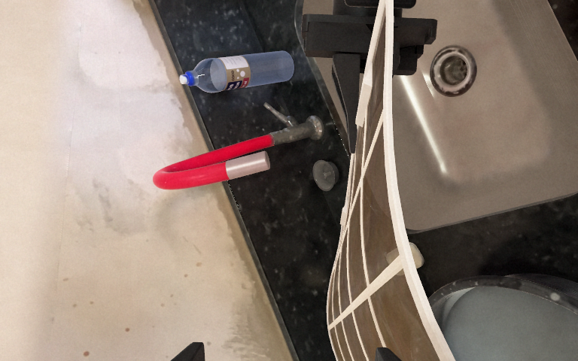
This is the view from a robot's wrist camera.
> How far apart, point to point, are the red gooseneck tap near [294, 133] and the grey drain strainer near [325, 170], in inches? Roughly is fine. Leave out the unit.
4
> Between the clear plastic bottle near [232, 67] and the surface at [499, 65], what's the distance, in inches? Roughly is fine. Leave out the unit.
18
> Estimate the camera's range to the grey drain strainer near [325, 170]. Report lengths in inches. Roughly is fine. Leave out the unit.
32
> Is the surface at [499, 65] set back farther from the camera than the surface at [427, 186]?
nope
